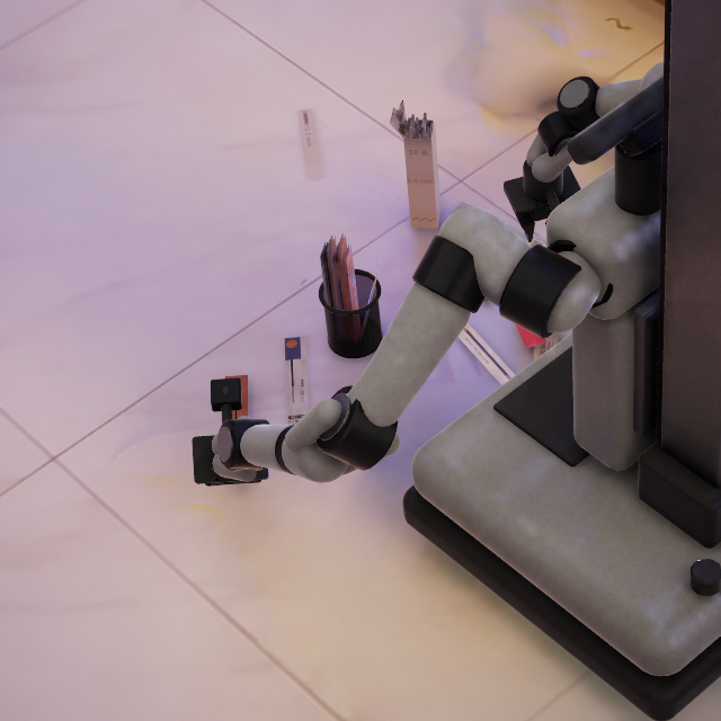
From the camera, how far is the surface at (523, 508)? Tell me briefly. Depth: 3.11 meters.
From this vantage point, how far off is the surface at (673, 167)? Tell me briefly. It's 2.69 meters away.
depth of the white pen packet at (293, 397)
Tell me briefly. 3.53 meters.
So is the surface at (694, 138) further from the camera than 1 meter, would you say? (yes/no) Yes
